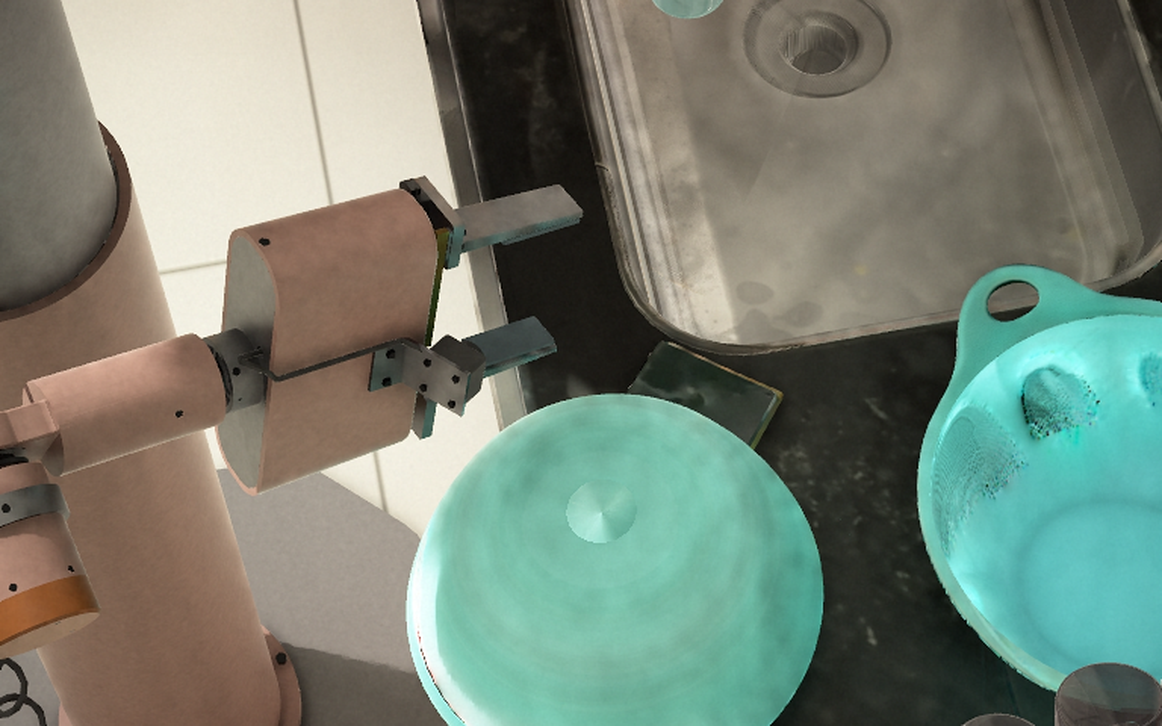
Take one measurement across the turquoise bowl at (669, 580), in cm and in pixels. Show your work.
True size ≈ 20.7 cm
Edge pixels: (414, 559), (819, 559)
Size in pixels = 819 - 414 = 405 px
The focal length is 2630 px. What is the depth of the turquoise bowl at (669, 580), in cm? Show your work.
Depth = focal length × true size / size in pixels = 2630 × 20.7 / 405 = 134.4 cm
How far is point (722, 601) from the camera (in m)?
1.284
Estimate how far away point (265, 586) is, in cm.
237.2
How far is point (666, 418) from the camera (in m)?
1.332
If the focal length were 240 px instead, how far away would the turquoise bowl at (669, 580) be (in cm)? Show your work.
Depth = focal length × true size / size in pixels = 240 × 20.7 / 405 = 12.3 cm
